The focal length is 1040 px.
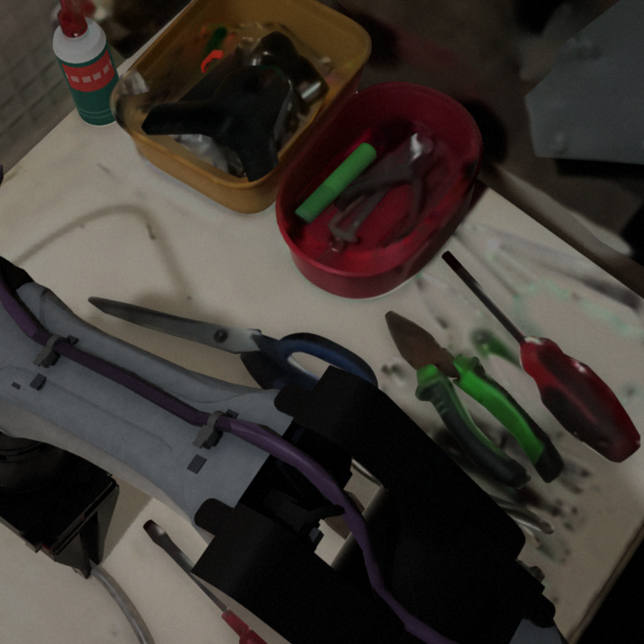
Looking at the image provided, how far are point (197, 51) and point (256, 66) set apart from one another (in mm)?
59

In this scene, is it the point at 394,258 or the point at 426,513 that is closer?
the point at 426,513

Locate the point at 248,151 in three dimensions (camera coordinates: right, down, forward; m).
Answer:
(-0.058, -0.135, 0.821)

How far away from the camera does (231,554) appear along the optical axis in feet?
1.17

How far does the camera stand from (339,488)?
370mm

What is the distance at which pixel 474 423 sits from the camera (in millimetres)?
743

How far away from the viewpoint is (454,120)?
2.708ft

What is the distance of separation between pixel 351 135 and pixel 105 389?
0.48m

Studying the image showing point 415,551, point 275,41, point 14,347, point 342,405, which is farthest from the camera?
point 275,41

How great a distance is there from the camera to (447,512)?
15.56 inches

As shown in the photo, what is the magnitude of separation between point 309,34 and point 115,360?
0.51 meters

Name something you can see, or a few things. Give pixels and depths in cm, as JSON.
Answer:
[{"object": "grey sheet", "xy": [600, 80], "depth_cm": 89.9}, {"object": "blue handled scissors", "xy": [273, 366], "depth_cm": 76.3}, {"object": "green marker", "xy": [326, 197], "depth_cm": 81.7}, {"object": "black three-armed bracket", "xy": [240, 116], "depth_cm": 82.9}]

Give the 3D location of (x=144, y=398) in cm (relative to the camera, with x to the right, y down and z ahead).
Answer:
(-7.0, 3.0, 41.3)

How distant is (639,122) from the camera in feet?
2.90

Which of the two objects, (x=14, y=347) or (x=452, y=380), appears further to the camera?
(x=452, y=380)

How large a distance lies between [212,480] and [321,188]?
471mm

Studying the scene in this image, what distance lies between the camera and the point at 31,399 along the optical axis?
1.440 ft

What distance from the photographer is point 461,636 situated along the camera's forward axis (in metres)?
0.40
